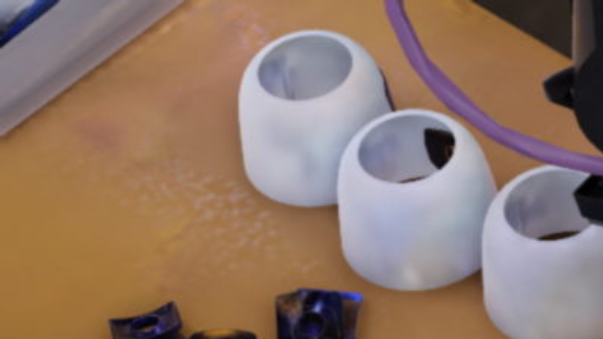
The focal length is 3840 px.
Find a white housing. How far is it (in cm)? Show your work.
Position in the image: (392, 236)
Edge pixels: (417, 108), (417, 290)
Size in pixels = 290 - 108 = 182 px
Actual size ≈ 7.3 cm
Depth = focal length · actual size / size in pixels = 3840 · 7.3 / 182 = 154.0 cm
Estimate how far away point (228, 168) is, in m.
1.593
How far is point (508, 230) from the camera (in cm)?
148.2
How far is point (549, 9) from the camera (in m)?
2.114
